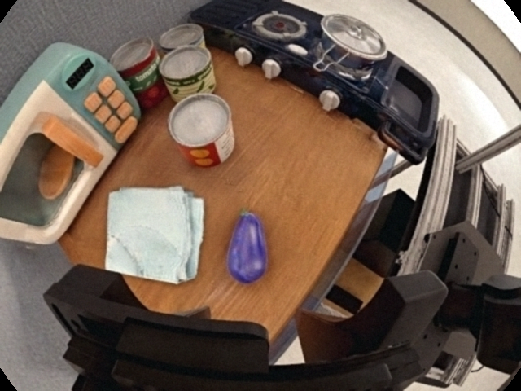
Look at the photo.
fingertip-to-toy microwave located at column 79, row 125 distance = 24 cm.
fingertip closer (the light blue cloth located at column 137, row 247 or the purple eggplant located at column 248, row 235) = The purple eggplant.
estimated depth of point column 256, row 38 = 25 cm.
